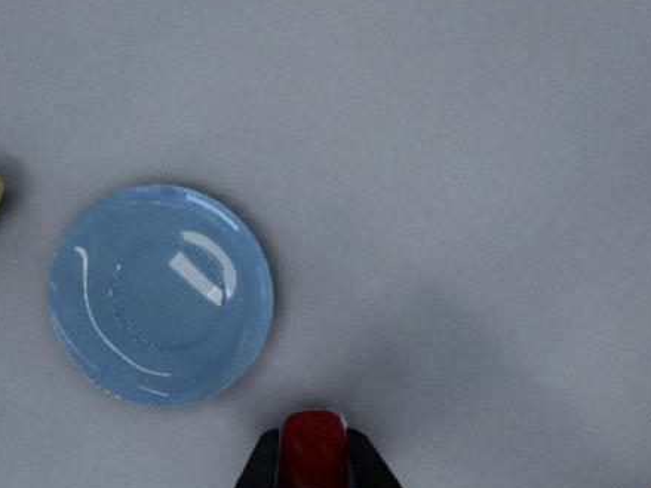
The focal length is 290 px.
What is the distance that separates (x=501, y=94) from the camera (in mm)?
134

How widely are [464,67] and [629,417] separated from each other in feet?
0.582

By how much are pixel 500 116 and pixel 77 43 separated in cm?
18.4

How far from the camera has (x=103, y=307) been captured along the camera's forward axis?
0.383ft

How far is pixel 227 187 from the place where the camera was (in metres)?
0.124

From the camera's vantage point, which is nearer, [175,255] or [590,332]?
[175,255]

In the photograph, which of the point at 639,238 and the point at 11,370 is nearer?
the point at 11,370

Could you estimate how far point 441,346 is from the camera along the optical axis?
13.5 centimetres

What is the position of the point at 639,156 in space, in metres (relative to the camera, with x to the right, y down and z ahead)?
(0.136, -0.038, 0.141)

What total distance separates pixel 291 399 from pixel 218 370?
3.6cm

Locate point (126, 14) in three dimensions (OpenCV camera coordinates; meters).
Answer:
(-0.086, -0.097, 0.117)

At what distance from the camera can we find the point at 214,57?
0.398 ft

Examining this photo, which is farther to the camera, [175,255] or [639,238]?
[639,238]

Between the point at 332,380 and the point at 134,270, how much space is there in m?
0.102

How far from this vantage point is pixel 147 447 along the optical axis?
0.124 meters

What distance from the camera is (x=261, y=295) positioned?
12.0cm

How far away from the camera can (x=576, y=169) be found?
0.453 ft
